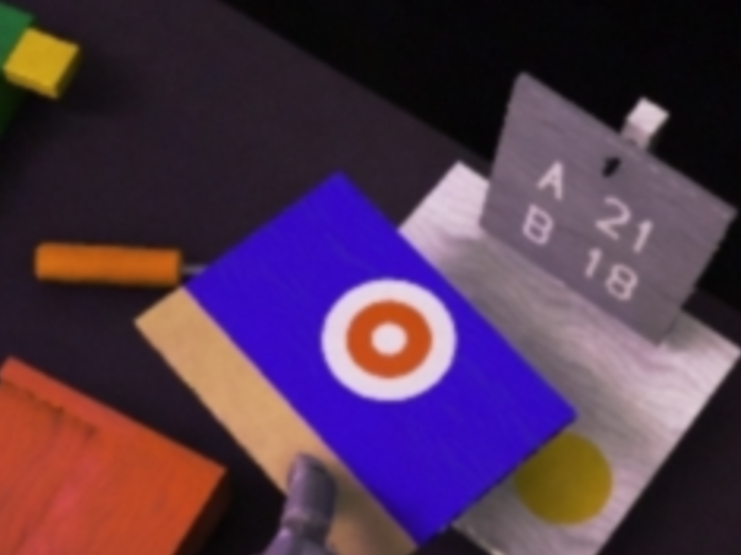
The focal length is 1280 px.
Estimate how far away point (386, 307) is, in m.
0.604
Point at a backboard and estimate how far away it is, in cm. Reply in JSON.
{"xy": [383, 345], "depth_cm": 59.7}
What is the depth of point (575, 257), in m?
0.651
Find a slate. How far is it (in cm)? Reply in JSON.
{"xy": [600, 244], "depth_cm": 63.1}
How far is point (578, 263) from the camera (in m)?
0.653
